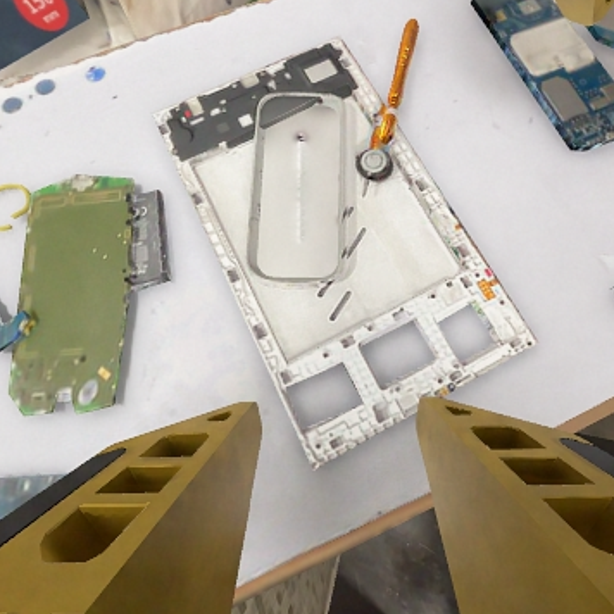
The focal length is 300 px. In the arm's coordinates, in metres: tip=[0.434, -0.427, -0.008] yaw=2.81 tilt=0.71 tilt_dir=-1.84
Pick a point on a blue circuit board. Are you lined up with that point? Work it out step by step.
Blue circuit board: pixel (545, 37)
Going straight down, the gripper lands at: (343, 403)
Offset right in the picture ≈ 0.131 m
Offset up in the picture ≈ 0.215 m
Picture right, in the arm's axes = (cos(yaw), sin(yaw)) = (cos(2.81), sin(2.81)) = (-0.946, 0.326)
Picture up, in the arm's axes = (-sin(yaw), cos(yaw)) = (-0.326, -0.946)
Move = offset right × picture right + offset up × picture up = 0.131 × (-0.946, 0.326) + 0.215 × (-0.326, -0.946) = (-0.194, -0.161) m
Target = tip + move = (0.434, -0.427) + (-0.194, -0.161) = (0.240, -0.588) m
Distance to move = √((-0.194)² + (-0.161)²) = 0.252 m
Lined up (within 0.02 m)? 0.252 ≥ 0.02, so no
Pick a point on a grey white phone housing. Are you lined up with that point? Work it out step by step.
Grey white phone housing: pixel (340, 107)
Going straight down, the gripper lands at: (343, 403)
Offset right in the picture ≈ 0.004 m
Offset up in the picture ≈ 0.165 m
Picture right, in the arm's axes = (cos(yaw), sin(yaw)) = (cos(2.81), sin(2.81)) = (-0.946, 0.326)
Picture up, in the arm's axes = (-sin(yaw), cos(yaw)) = (-0.326, -0.946)
Move = offset right × picture right + offset up × picture up = 0.004 × (-0.946, 0.326) + 0.165 × (-0.326, -0.946) = (-0.058, -0.155) m
Target = tip + move = (0.434, -0.427) + (-0.058, -0.155) = (0.376, -0.582) m
Distance to move = √((-0.058)² + (-0.155)²) = 0.165 m
Lined up (within 0.02 m)? 0.165 ≥ 0.02, so no
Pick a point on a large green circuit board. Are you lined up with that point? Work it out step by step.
Large green circuit board: pixel (61, 280)
Going straight down, the gripper lands at: (343, 403)
Offset right in the picture ≈ -0.140 m
Offset up in the picture ≈ 0.064 m
Picture right, in the arm's axes = (cos(yaw), sin(yaw)) = (cos(2.81), sin(2.81)) = (-0.946, 0.326)
Picture up, in the arm's axes = (-sin(yaw), cos(yaw)) = (-0.326, -0.946)
Move = offset right × picture right + offset up × picture up = -0.140 × (-0.946, 0.326) + 0.064 × (-0.326, -0.946) = (0.112, -0.106) m
Target = tip + move = (0.434, -0.427) + (0.112, -0.106) = (0.546, -0.533) m
Distance to move = √(0.112² + (-0.106)²) = 0.154 m
Lined up (within 0.02 m)? 0.154 ≥ 0.02, so no
